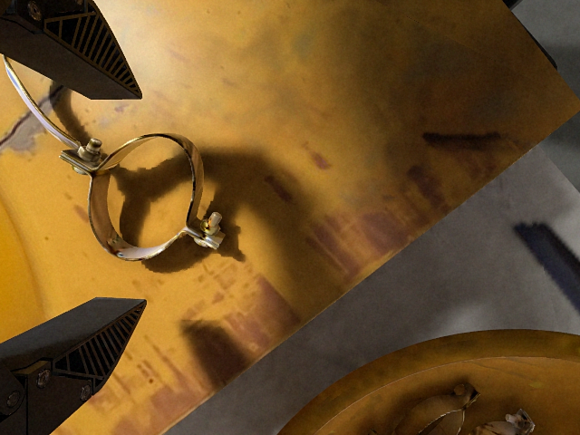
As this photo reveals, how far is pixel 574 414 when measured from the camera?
0.937 ft

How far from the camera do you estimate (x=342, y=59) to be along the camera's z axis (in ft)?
0.648

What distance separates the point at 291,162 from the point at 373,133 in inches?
2.06

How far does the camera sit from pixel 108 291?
209 mm

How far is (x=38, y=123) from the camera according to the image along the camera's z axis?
20.5 centimetres

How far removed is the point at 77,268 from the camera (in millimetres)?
209

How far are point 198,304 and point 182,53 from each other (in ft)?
0.512

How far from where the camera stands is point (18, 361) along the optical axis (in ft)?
0.330

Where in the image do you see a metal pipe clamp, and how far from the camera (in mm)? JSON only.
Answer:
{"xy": [98, 175], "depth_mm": 180}

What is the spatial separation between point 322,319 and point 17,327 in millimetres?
241

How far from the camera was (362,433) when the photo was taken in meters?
0.313

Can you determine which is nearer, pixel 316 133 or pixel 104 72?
pixel 104 72

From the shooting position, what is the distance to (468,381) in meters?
0.298

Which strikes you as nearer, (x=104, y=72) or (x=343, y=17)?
(x=104, y=72)

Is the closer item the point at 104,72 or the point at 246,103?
the point at 104,72

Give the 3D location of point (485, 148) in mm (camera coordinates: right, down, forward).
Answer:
(115, -41, 198)

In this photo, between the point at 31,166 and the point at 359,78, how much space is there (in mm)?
213

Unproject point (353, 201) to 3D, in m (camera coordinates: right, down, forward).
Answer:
(0.039, -0.010, 0.201)
